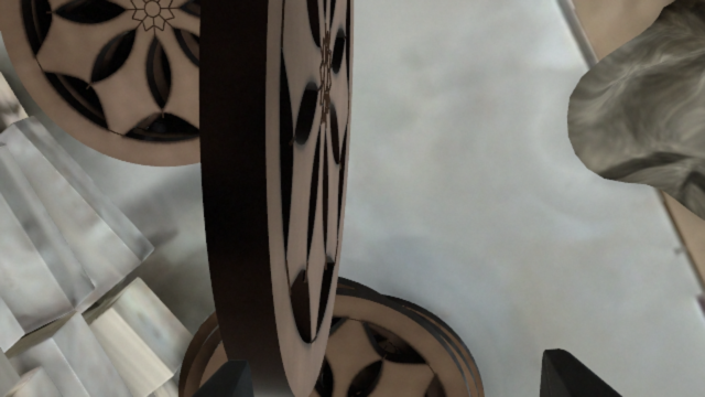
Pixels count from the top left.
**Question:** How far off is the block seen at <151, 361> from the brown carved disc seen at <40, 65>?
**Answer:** Somewhere around 5.9 in.

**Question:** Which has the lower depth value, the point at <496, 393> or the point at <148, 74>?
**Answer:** The point at <148, 74> is closer to the camera.

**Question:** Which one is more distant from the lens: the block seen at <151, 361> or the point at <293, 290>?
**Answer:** The block seen at <151, 361>, by depth.

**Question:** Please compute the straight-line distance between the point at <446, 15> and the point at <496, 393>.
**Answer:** The distance is about 8.4 in.

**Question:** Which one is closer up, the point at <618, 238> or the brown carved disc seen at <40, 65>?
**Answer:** Pretty sure it's the brown carved disc seen at <40, 65>.

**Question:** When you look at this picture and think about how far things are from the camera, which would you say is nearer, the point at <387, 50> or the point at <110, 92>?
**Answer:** Looks like the point at <110, 92>.

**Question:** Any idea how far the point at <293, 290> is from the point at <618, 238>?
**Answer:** About 12.6 in apart.

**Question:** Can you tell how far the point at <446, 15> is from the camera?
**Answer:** About 16.9 in from the camera.

